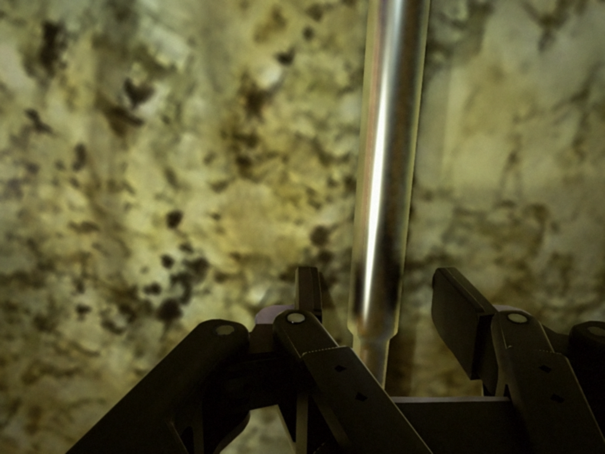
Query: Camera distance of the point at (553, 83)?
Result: 0.152 meters.
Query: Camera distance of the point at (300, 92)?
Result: 0.151 meters.
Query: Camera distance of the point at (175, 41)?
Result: 0.146 meters.
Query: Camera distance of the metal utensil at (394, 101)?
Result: 0.134 meters.
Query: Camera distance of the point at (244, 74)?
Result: 0.149 meters.
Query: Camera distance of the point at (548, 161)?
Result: 0.159 meters.
